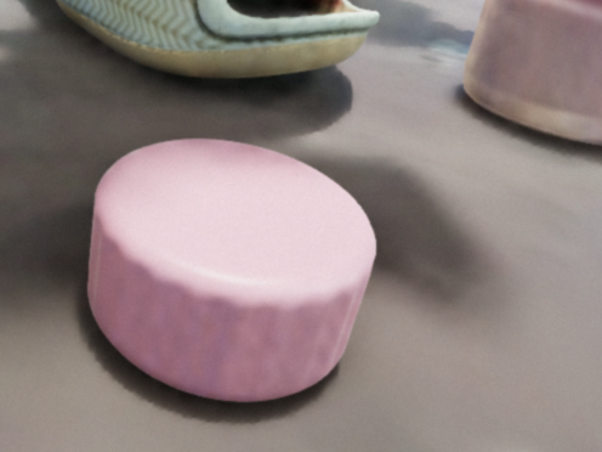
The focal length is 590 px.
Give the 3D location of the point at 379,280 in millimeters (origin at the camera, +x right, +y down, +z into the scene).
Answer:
(16, 11, 151)

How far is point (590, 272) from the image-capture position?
178 millimetres

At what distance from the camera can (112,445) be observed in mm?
95

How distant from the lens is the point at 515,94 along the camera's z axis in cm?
25.5

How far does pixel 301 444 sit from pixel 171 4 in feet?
0.49

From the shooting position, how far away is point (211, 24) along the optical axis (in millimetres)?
186

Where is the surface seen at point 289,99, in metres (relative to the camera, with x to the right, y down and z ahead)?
(-0.006, -0.051, 0.238)

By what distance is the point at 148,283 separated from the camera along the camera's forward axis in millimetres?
96

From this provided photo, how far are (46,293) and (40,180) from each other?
0.145 ft

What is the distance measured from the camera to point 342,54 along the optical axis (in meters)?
0.21

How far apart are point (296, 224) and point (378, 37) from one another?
0.867 ft

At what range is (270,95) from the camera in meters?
0.24

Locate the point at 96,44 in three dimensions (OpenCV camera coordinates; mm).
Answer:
(-91, -81, 246)

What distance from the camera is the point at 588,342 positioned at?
0.500ft

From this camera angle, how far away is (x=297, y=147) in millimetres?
202

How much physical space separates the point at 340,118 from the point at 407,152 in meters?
0.03
